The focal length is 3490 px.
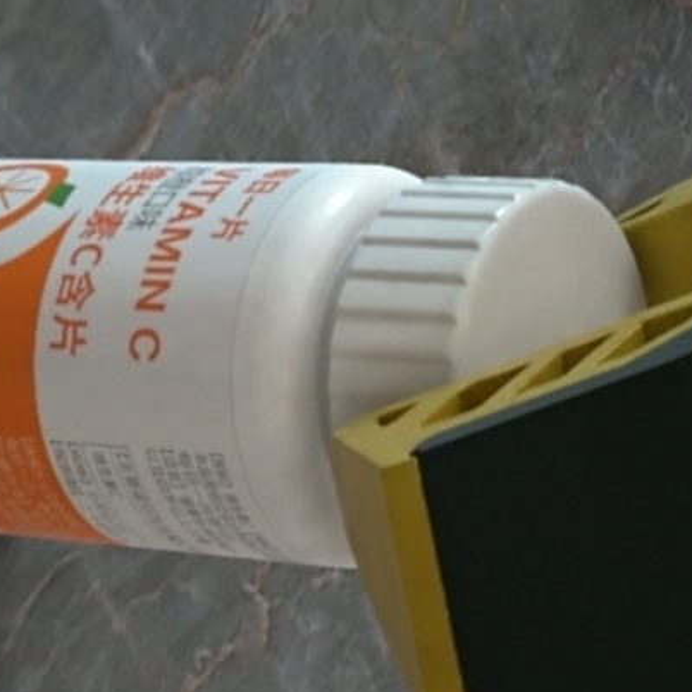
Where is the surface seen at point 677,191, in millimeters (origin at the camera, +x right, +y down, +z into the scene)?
(37, -17, 385)

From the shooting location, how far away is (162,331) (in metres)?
0.368

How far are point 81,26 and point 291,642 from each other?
96 millimetres

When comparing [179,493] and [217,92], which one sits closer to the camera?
[179,493]

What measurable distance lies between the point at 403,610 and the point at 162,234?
6.2cm

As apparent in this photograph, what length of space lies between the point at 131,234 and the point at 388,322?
36 millimetres

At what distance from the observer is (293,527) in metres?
0.368

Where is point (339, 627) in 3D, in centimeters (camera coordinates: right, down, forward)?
(-0.1, 3.9, 48.9)

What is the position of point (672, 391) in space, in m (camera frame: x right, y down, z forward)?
(0.028, 0.004, 0.298)

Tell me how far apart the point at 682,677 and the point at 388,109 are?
0.196 metres

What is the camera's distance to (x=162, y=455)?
371 millimetres

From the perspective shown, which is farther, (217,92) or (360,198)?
(217,92)

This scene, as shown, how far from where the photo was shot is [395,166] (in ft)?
1.628

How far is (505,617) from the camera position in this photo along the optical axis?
320 millimetres

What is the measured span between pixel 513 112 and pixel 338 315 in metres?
0.170

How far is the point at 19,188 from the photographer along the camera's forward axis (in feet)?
1.285

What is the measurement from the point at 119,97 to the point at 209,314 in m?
0.083

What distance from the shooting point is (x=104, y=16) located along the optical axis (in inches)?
17.26

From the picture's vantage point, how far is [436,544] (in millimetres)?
323

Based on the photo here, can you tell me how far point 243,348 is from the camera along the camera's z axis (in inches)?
14.24
